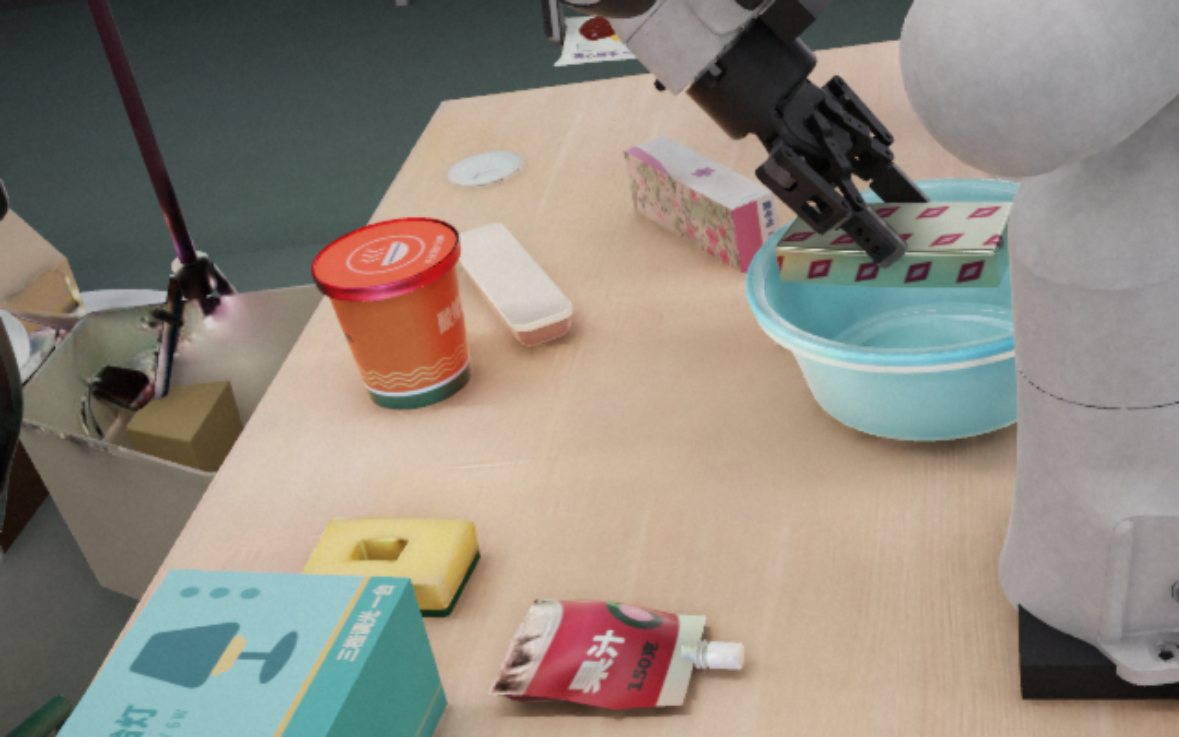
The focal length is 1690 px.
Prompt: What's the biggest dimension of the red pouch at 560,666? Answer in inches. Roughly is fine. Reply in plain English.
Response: It comes to about 4 inches.

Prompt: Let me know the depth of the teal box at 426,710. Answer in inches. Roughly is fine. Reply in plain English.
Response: I'd say 37 inches.

